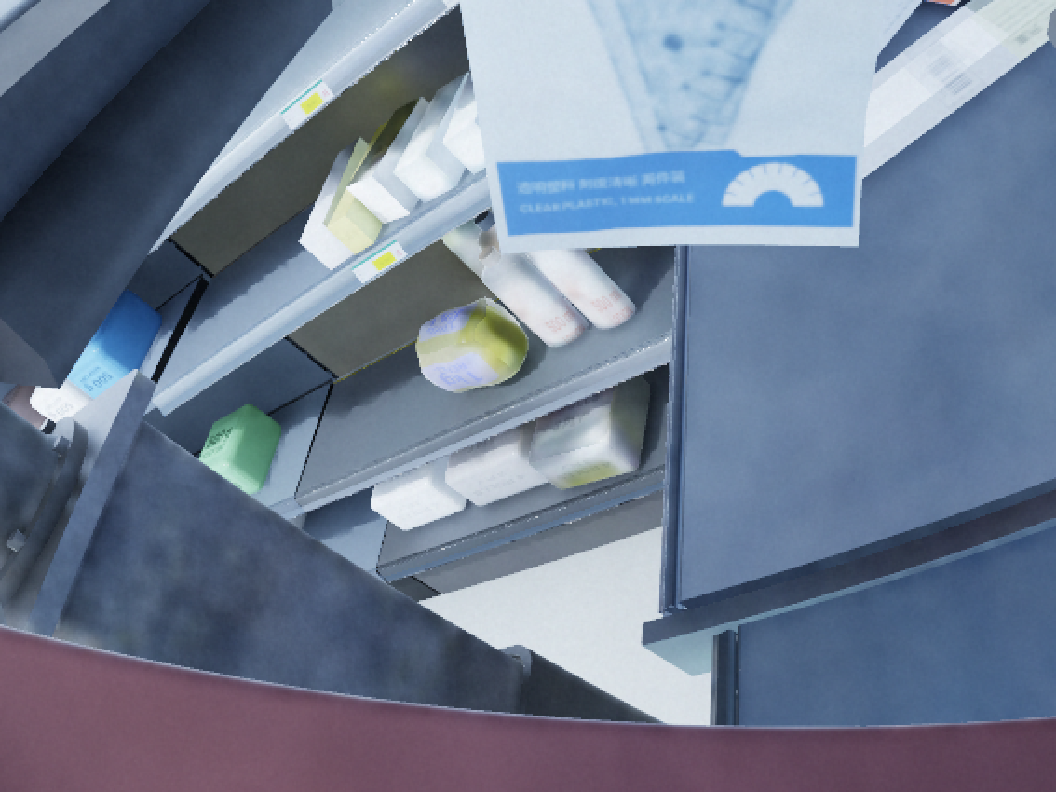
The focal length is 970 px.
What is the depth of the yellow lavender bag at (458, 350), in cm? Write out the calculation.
Physical size ≈ 19.0 cm
Endpoints: (419, 364), (523, 329)
Apparent size = √((523 − 419)² + (364 − 329)²) = 110 px
Depth = focal length × physical size ÷ apparent size = 970 × 19.0 ÷ 110 = 167.5 cm
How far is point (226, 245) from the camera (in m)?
1.77
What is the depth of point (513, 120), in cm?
18.3
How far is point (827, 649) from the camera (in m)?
0.26
